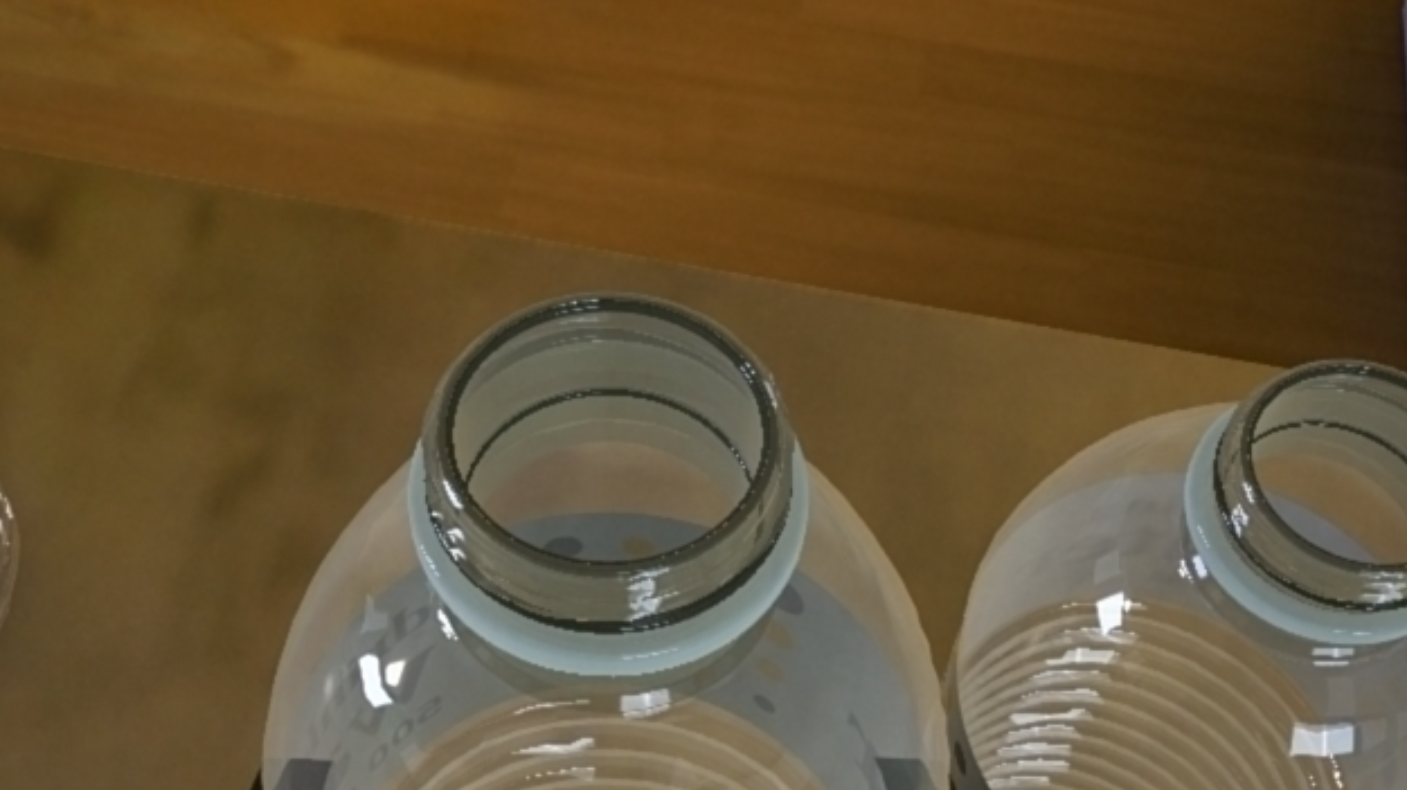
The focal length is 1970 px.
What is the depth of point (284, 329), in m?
0.424
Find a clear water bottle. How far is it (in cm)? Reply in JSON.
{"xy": [642, 746], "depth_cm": 14.3}
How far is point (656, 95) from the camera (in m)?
1.595
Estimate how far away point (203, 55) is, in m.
1.611
